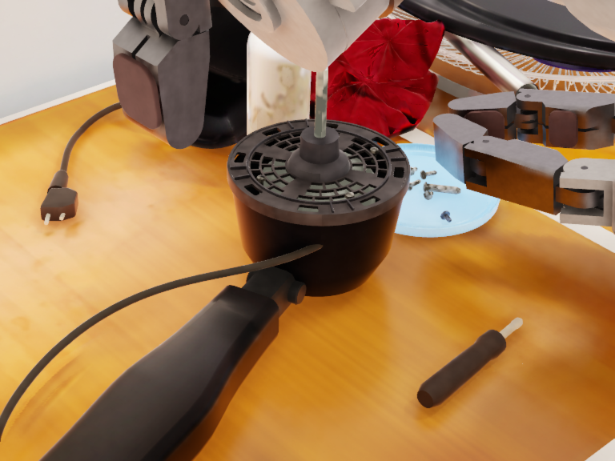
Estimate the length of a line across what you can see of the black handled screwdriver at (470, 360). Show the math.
True size ≈ 1.7 cm
Edge pixels: (463, 351), (479, 371)
Size in the image = √((479 - 463)² + (371 - 351)²) = 26 px
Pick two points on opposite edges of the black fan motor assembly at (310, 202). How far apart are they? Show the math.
True size ≈ 13.5 cm
Edge pixels: (249, 258), (385, 136)
Size in the image = √((385 - 249)² + (258 - 136)²) = 183 px
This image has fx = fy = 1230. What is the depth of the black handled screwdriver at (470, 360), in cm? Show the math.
Distance = focal length · true size / size in the image = 1230 · 1.7 / 26 = 80.4 cm
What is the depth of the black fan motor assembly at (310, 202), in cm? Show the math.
Distance = focal length · true size / size in the image = 1230 · 13.5 / 183 = 90.7 cm
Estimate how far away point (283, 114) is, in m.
0.95
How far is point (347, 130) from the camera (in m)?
0.90
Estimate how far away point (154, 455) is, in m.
0.69
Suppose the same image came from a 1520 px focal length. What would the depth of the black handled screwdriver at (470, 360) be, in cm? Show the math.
Distance = focal length · true size / size in the image = 1520 · 1.7 / 26 = 99.4 cm
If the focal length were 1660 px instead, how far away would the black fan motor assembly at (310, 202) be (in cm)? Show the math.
Distance = focal length · true size / size in the image = 1660 · 13.5 / 183 = 122.5 cm
